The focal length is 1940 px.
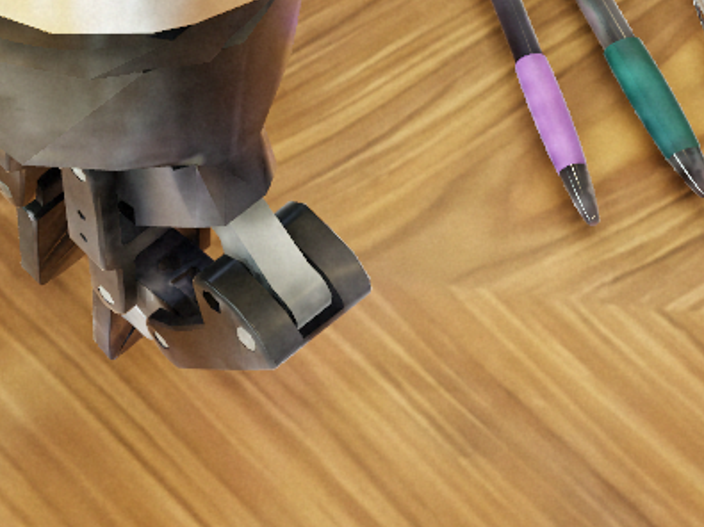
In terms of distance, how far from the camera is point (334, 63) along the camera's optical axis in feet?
1.766

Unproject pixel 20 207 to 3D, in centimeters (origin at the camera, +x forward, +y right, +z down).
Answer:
(43.4, -7.4, -1.3)

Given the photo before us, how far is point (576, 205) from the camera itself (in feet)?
1.710

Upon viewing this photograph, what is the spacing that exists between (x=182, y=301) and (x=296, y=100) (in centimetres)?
13.0

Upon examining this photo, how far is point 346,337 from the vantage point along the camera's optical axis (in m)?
0.501

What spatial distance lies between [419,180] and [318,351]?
0.193 feet

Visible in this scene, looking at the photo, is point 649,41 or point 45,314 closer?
point 45,314

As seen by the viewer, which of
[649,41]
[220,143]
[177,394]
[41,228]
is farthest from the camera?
[649,41]

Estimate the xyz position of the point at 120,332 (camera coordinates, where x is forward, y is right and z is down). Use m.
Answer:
(0.456, -0.055, 0.016)

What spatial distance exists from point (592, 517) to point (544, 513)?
1.2cm

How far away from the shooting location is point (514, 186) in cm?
52.8

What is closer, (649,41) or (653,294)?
(653,294)

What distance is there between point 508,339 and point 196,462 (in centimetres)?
8.9

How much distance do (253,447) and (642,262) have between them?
0.119 metres

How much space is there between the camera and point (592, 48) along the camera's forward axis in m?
0.552

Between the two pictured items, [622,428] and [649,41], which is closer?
[622,428]

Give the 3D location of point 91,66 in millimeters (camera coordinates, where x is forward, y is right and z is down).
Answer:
(313, -42, -32)

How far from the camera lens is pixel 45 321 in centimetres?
49.2

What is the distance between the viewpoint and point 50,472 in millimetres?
474

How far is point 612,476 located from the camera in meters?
0.494

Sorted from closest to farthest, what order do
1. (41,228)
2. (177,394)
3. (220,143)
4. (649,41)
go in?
(220,143) < (41,228) < (177,394) < (649,41)

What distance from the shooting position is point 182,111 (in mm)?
333

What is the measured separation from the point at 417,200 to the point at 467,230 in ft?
0.052
